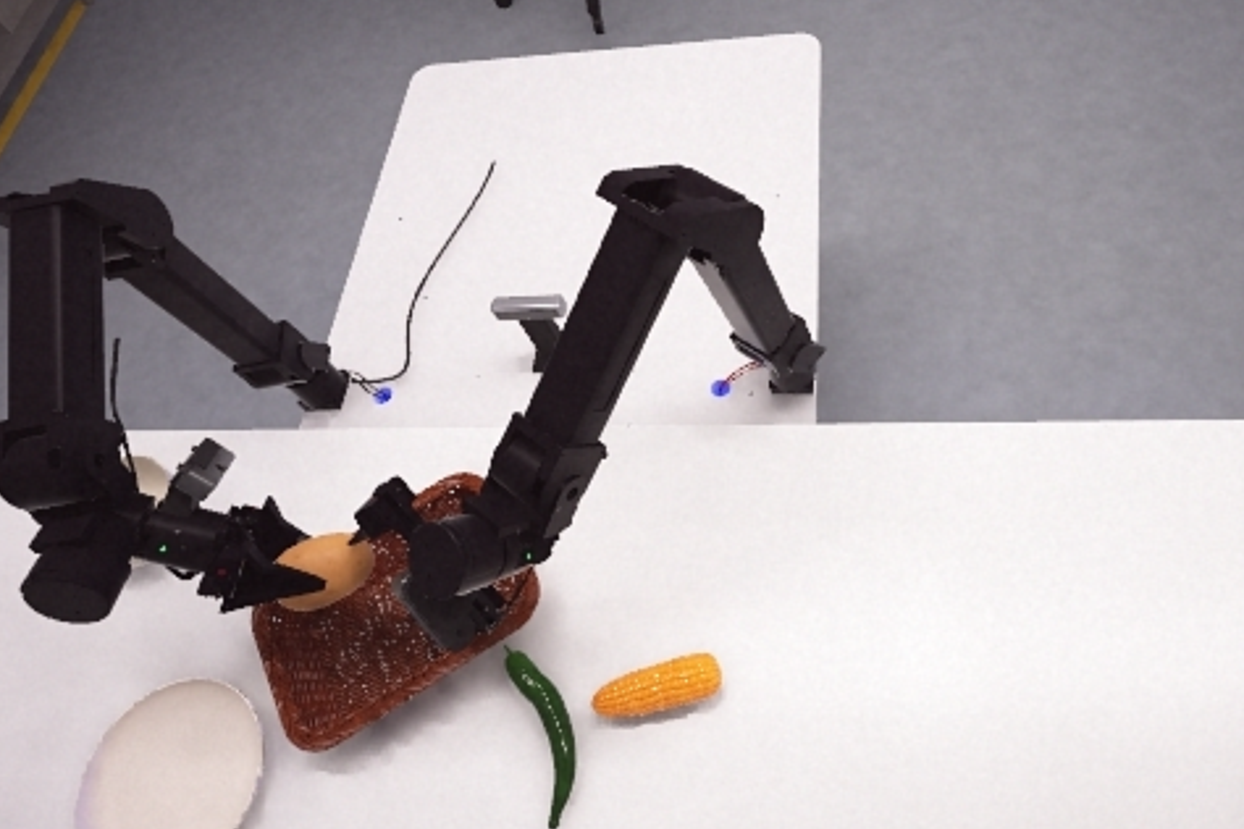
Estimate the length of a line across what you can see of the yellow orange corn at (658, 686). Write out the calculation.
Real size ≈ 13.7 cm
Opposite edges: (590, 703), (721, 671)
Apparent size = √((721 - 590)² + (703 - 671)²) = 135 px
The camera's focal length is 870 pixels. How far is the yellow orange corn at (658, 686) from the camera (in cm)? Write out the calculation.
Depth = focal length × real size / apparent size = 870 × 13.7 / 135 = 88.3 cm
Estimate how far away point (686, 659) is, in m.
0.876
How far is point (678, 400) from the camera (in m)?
1.091
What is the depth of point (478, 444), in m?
1.078
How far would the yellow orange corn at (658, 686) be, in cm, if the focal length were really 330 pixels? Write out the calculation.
Depth = focal length × real size / apparent size = 330 × 13.7 / 135 = 33.5 cm
